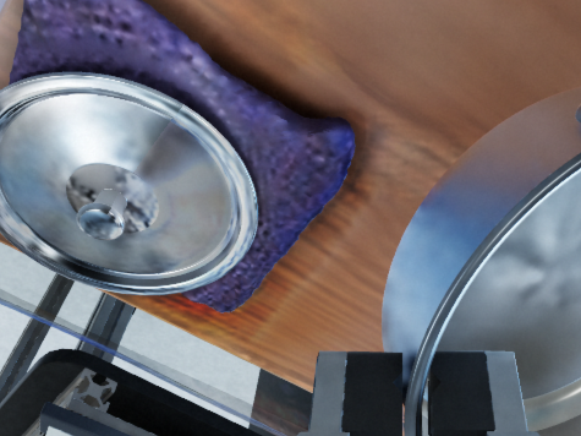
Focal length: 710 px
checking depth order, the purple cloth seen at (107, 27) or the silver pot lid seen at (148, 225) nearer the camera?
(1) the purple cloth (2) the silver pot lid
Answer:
1
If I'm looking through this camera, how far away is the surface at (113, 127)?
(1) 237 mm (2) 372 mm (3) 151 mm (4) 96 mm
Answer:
1
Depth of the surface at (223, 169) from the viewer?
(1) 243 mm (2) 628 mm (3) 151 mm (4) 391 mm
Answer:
1
